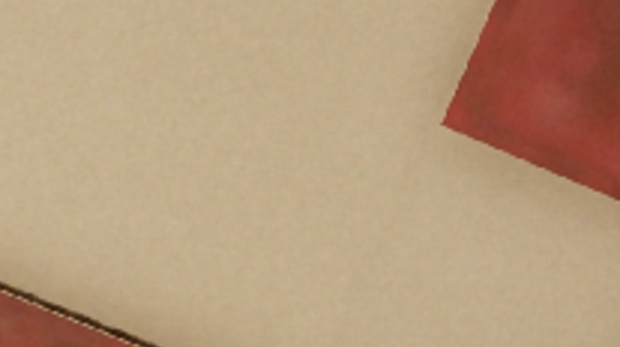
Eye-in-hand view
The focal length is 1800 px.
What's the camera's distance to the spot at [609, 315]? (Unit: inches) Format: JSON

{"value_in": 9.2}

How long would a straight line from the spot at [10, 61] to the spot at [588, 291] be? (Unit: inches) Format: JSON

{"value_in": 3.1}

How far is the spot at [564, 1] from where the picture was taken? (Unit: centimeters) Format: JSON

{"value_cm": 22.3}

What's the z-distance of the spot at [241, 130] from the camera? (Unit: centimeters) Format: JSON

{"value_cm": 22.8}

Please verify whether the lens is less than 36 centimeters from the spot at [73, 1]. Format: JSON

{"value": true}

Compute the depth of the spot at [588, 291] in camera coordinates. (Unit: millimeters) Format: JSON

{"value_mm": 232}

